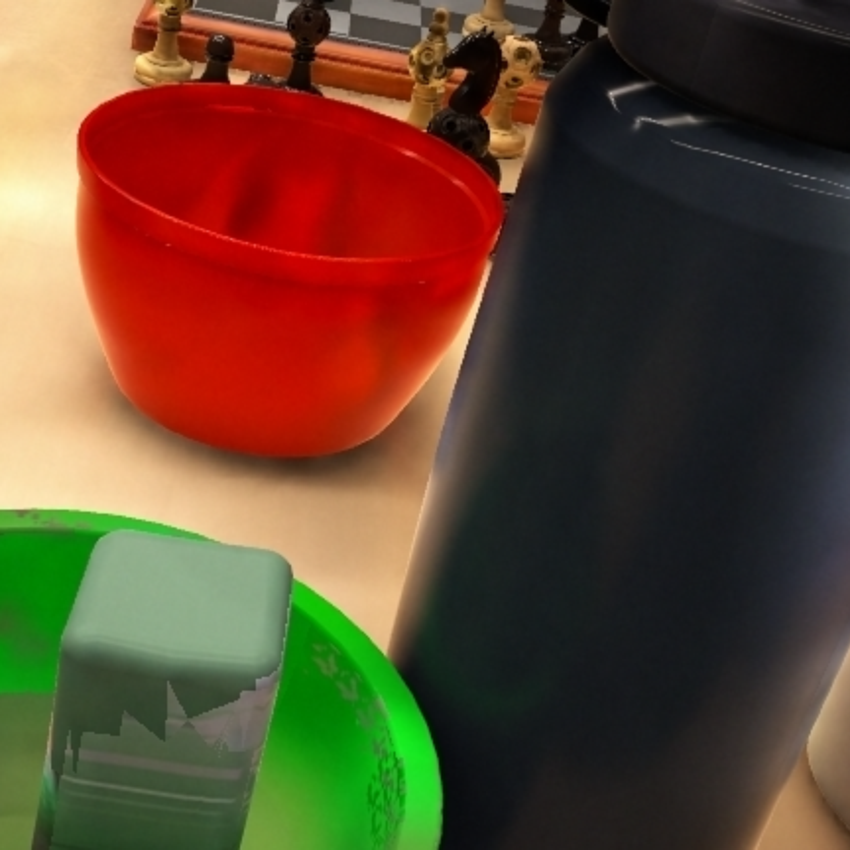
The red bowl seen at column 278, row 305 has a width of 4.8 in.
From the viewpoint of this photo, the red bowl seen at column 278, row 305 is 17.9 in away.
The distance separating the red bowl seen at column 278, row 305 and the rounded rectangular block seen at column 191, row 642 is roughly 8.7 in.
